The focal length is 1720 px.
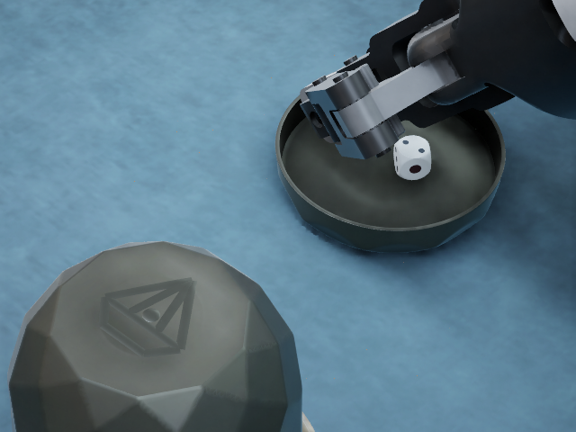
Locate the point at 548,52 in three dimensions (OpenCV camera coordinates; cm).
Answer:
(7.1, -4.5, 46.9)

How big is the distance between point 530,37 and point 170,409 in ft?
0.502

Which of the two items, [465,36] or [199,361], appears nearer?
[199,361]

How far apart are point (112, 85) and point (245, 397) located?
0.914 ft

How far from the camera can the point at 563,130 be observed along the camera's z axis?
64.5cm

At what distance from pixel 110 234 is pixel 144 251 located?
0.186 m

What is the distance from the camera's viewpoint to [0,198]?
615 millimetres

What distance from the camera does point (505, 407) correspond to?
558 mm

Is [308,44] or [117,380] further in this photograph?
[308,44]

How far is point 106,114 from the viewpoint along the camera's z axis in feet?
2.116

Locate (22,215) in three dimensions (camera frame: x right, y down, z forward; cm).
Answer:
(-9.4, 0.0, 61.0)

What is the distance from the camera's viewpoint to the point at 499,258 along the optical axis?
60.1 cm

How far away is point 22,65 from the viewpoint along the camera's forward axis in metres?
0.662

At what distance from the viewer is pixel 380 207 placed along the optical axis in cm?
60.5

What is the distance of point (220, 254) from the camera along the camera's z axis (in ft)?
1.967

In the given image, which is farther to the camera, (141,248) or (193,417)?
(141,248)

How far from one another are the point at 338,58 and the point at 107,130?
0.317 ft
